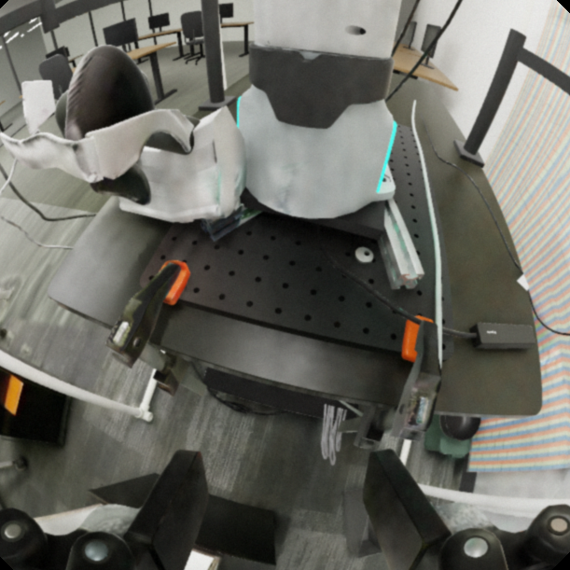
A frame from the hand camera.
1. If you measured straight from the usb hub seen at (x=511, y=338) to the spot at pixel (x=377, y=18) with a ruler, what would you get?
The spot at pixel (x=377, y=18) lies at a distance from the usb hub seen at (x=511, y=338) of about 306 millimeters.
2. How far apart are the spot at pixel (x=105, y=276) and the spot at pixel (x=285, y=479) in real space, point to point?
The distance from the spot at pixel (x=105, y=276) to the spot at pixel (x=285, y=479) is 979 millimeters.
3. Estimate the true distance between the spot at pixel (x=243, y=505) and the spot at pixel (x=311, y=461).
Measured point to point, the spot at pixel (x=243, y=505) and the spot at pixel (x=311, y=461) are 315 millimeters apart.
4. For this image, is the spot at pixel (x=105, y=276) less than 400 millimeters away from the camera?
Yep
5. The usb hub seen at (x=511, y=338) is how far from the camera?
The estimated depth of the usb hub seen at (x=511, y=338) from the camera is 211 millimeters.
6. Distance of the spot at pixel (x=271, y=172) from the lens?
The spot at pixel (x=271, y=172) is at a depth of 219 millimeters.
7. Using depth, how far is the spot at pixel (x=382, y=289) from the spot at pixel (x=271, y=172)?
The distance from the spot at pixel (x=382, y=289) to the spot at pixel (x=271, y=172) is 145 millimeters.
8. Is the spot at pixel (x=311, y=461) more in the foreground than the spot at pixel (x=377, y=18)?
Nope
